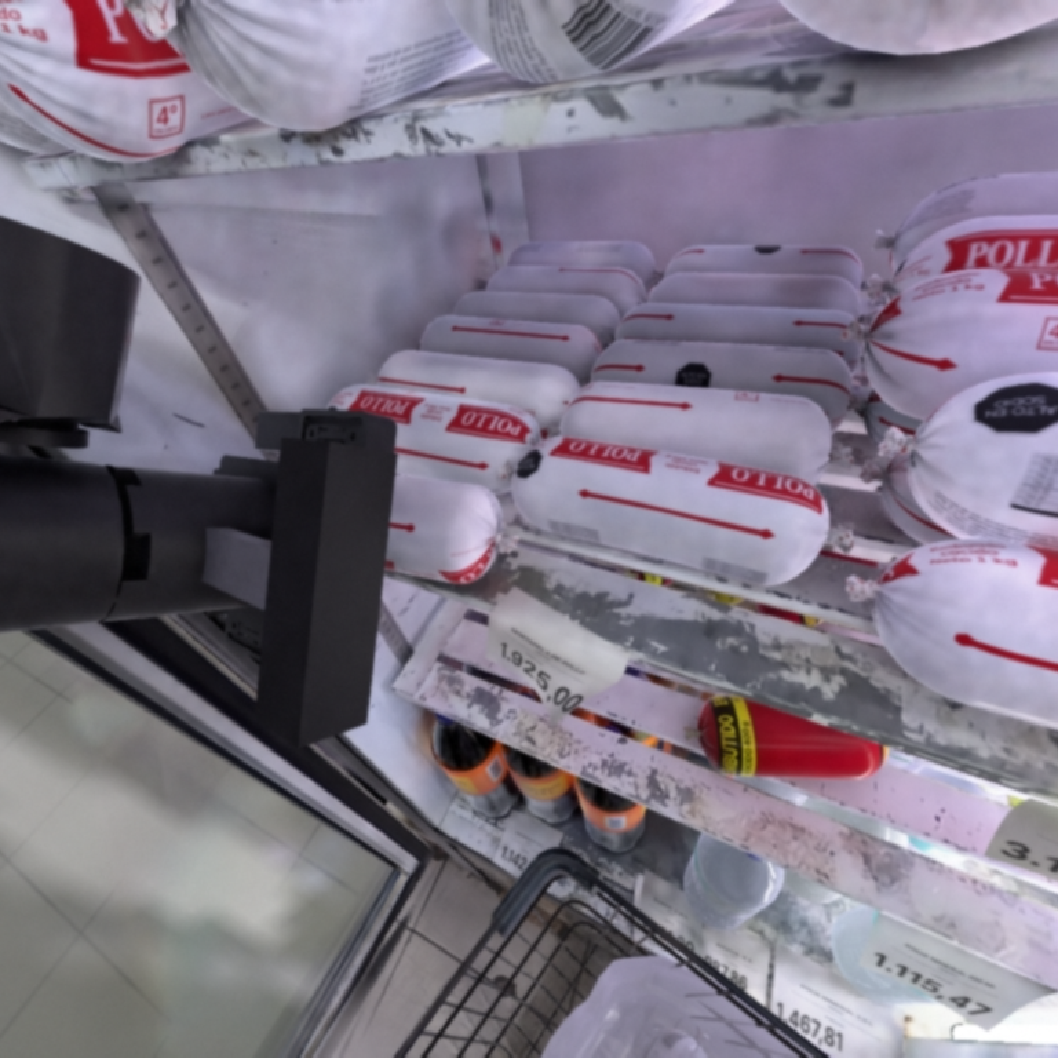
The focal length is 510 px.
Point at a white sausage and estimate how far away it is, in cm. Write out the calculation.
Pixel: (453, 544)
Edges: (447, 582), (460, 482)
Size in the image = √((460 − 447)² + (582 − 482)²) = 101 px
True size ≈ 6.1 cm
Depth = focal length × true size ÷ size in the image = 510 × 6.1 ÷ 101 = 30.8 cm
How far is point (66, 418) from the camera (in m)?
0.149
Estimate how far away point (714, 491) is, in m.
0.269
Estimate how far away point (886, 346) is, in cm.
26.0
